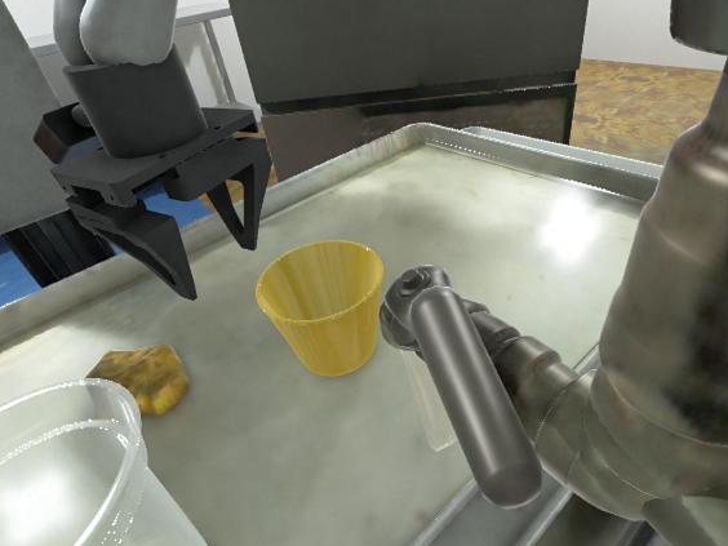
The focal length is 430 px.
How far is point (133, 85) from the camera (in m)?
0.212
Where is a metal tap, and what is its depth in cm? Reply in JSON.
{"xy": [701, 320], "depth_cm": 6.1}
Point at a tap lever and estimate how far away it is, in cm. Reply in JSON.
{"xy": [431, 313], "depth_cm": 9.3}
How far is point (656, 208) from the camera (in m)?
0.066
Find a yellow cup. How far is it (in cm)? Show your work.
Pixel: (340, 301)
Opposite edges: (294, 249), (372, 350)
Span in the image = sqrt((372 - 294)^2 + (350 - 249)^2) = 128 px
Physical span ≈ 9.7 cm
Distance from the camera = focal length * physical span / span in the image = 430 * 9.7 / 128 = 32.6 cm
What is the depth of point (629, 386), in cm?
7.6
